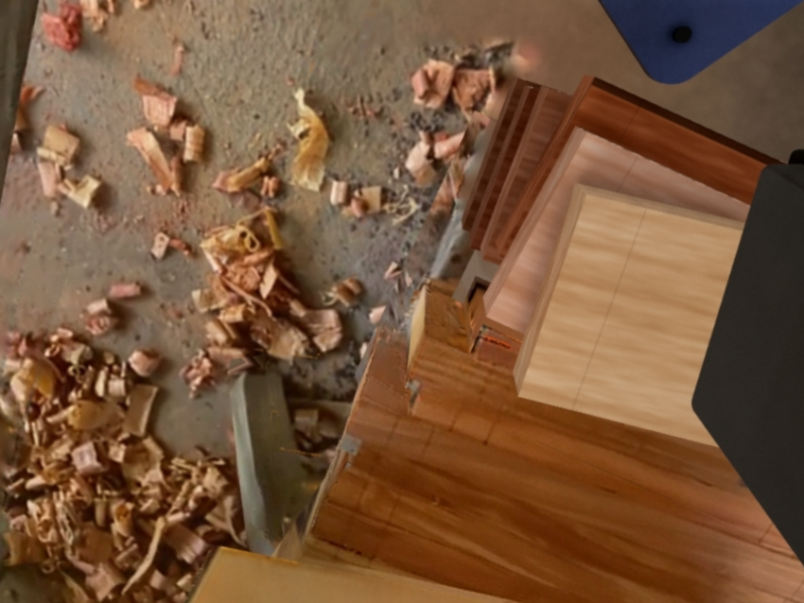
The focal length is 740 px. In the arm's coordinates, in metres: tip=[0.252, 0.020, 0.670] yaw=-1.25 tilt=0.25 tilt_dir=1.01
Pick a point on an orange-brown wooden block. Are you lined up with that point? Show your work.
Orange-brown wooden block: pixel (647, 572)
Where the gripper would land: (431, 72)
Error right in the picture: about 0.118 m
Error up in the picture: about -0.212 m
Picture right, in the arm's axes = (cos(yaw), sin(yaw)) = (cos(-1.25), sin(-1.25)) = (0.315, -0.949)
Picture up, in the arm's axes = (-sin(yaw), cos(yaw)) = (0.949, 0.315)
Move = error right * picture right + error up * picture up = 0.118 * (0.315, -0.949) + (-0.212) * (0.949, 0.315) = (-0.164, -0.179) m
Goal = tip + move = (0.252, 0.020) + (-0.164, -0.179) = (0.088, -0.159) m
Distance to move = sqrt((-0.164)^2 + (-0.179)^2) = 0.243 m
Lined up (within 0.02 m)? 0.243 >= 0.02, so no
